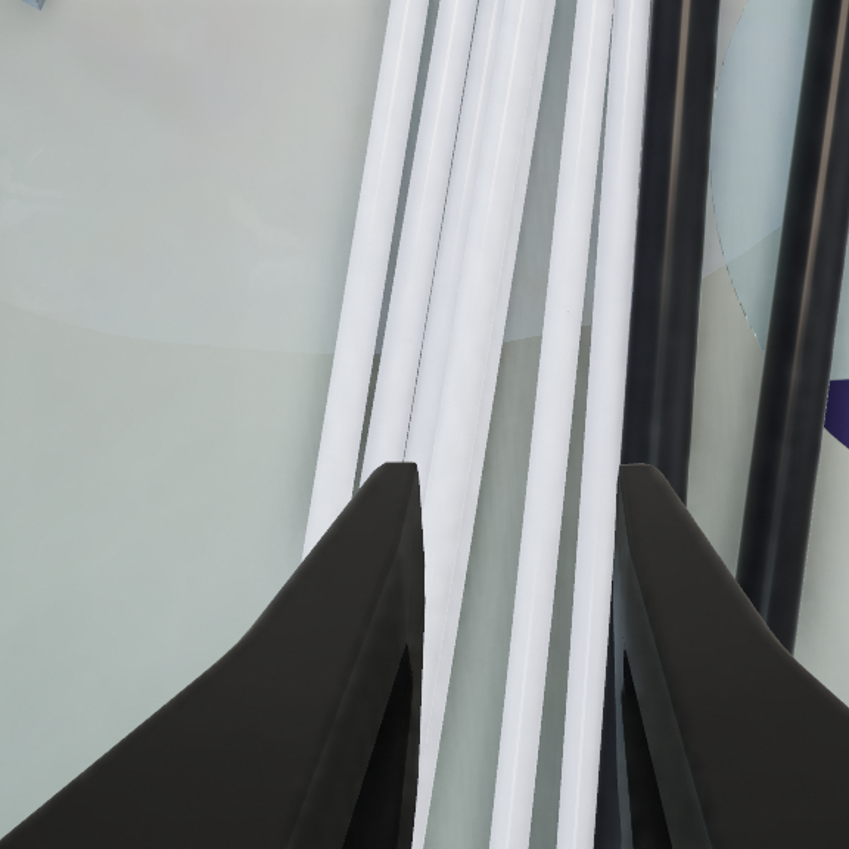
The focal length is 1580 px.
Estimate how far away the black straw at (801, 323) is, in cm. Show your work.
Real size ≈ 1.1 cm
Endpoints: (769, 320), (835, 328)
Apparent size = √((835 − 769)² + (328 − 320)²) = 66 px
Distance = focal length × real size ÷ apparent size = 1580 × 1.1 ÷ 66 = 26.3 cm
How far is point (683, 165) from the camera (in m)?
0.255
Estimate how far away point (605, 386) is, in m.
0.253
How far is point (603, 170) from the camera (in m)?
0.260
